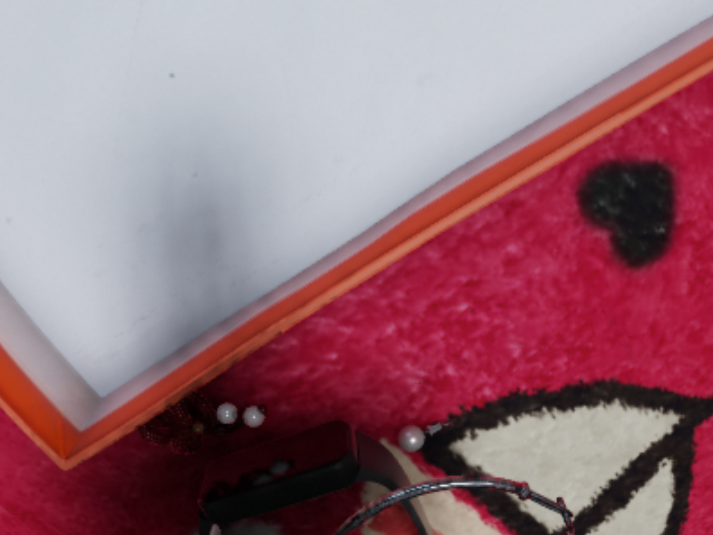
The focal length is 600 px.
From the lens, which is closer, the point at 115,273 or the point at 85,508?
the point at 115,273

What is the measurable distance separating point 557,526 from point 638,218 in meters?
0.103

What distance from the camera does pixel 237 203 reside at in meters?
0.144

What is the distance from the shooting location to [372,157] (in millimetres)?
144

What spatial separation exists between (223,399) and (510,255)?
0.088 metres

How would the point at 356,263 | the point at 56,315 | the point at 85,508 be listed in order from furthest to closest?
the point at 85,508 > the point at 56,315 > the point at 356,263

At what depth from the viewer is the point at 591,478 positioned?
17.8 cm

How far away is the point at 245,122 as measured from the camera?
0.460 ft

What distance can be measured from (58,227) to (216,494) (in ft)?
0.265

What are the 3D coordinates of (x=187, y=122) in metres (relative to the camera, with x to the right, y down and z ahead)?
(-0.039, -0.035, 0.139)

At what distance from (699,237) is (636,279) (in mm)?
25

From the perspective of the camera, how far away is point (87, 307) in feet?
0.481

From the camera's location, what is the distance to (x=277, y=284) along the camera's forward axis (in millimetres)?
151

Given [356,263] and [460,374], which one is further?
[460,374]

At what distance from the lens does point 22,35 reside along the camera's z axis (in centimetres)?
12.8

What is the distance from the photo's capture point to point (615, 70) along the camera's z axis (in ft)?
0.472

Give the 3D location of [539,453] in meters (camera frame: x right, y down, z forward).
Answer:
(0.057, 0.055, 0.174)

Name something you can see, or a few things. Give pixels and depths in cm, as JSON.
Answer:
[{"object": "black fitness band", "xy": [228, 487], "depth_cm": 14.7}, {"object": "dark red accessory", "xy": [200, 426], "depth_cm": 15.3}, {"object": "thin dark hoop", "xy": [528, 494], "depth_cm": 9.0}]
